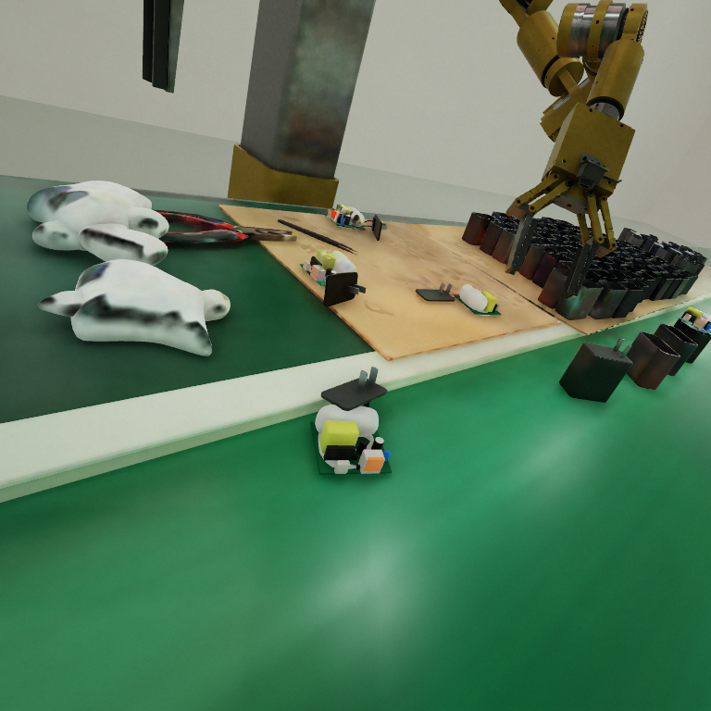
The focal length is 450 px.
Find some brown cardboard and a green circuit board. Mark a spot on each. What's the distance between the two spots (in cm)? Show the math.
Brown cardboard: at (467, 251), depth ~ 79.0 cm
Green circuit board: at (352, 430), depth ~ 28.6 cm
Offset across the image ~ 26.7 cm
Depth offset = 79.0 - 28.6 = 50.4 cm
Distance = sqrt(offset across the image**2 + depth offset**2) = sqrt(26.7**2 + 50.4**2) = 57.0 cm
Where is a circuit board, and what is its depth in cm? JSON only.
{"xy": [335, 282], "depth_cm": 43.2}
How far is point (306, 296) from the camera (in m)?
0.449
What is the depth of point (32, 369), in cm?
25.9
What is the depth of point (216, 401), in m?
0.285
